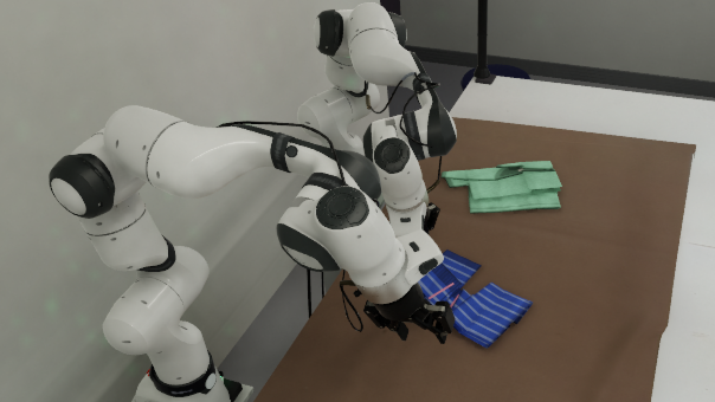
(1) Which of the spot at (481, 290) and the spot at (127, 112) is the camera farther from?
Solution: spot at (481, 290)
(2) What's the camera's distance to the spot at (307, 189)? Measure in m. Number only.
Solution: 1.05
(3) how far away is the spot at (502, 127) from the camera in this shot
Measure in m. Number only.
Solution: 2.31
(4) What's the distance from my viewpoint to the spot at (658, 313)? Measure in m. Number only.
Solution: 1.58
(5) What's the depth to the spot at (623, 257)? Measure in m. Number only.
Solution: 1.75
